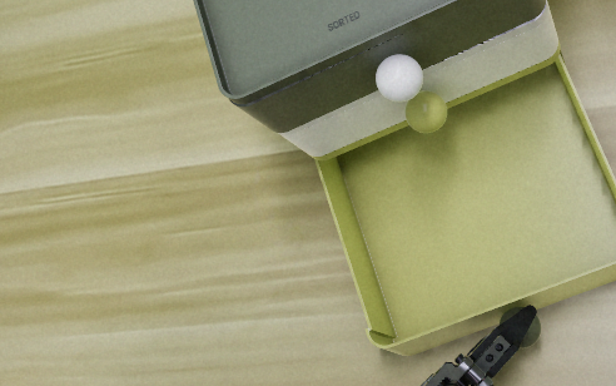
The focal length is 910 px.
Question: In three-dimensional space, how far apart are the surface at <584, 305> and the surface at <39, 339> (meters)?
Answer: 0.463 metres

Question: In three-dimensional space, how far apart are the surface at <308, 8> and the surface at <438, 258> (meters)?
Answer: 0.237 metres

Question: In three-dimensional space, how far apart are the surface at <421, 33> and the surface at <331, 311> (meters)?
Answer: 0.268 metres

